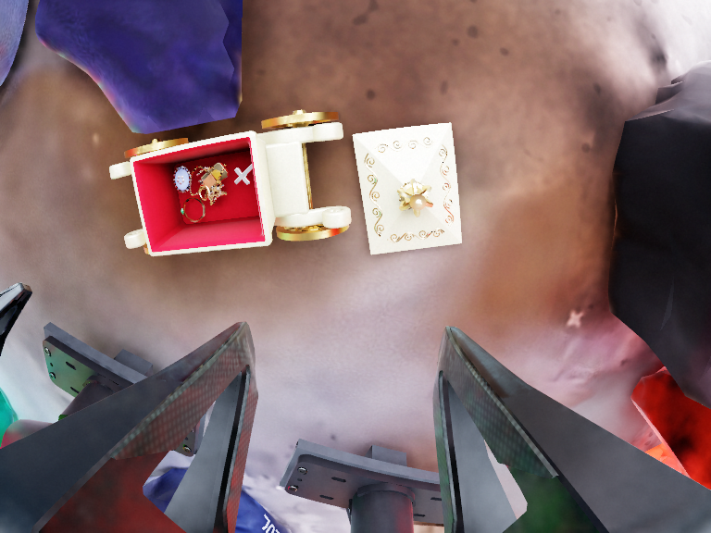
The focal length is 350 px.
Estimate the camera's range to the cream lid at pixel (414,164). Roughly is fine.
25 cm
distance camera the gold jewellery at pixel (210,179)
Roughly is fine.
22 cm
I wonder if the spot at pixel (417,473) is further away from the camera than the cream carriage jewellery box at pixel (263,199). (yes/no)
yes
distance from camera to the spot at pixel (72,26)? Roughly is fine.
17 cm
